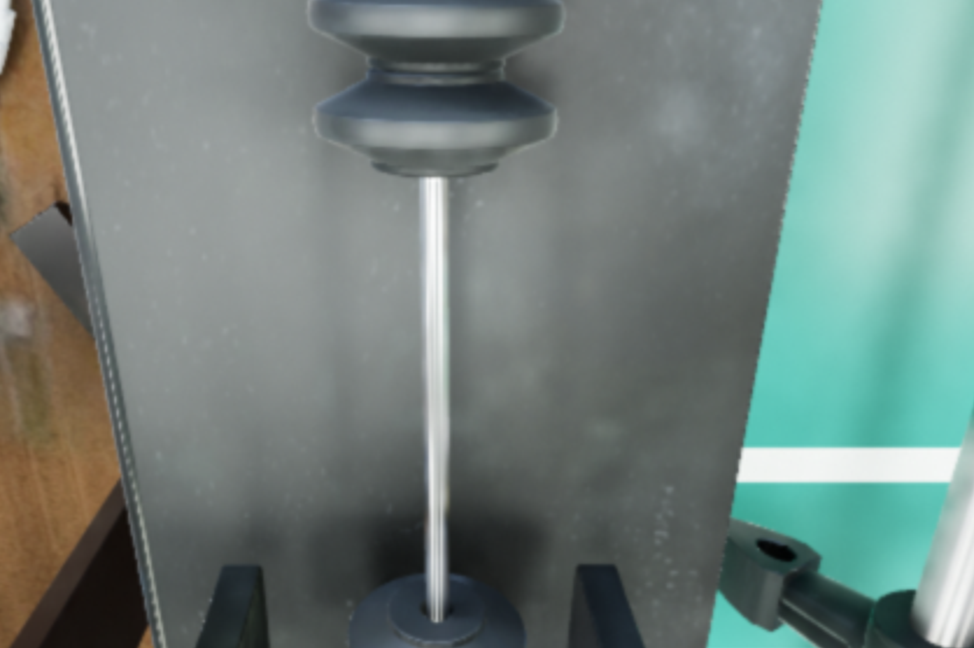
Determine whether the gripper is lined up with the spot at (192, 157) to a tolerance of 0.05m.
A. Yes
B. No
B.
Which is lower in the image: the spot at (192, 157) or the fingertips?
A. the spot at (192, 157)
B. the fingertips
B.
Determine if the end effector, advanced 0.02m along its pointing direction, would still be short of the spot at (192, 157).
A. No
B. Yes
A.
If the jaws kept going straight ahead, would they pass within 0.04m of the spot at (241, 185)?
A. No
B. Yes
A.
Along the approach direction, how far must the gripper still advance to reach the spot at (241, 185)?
0.008m
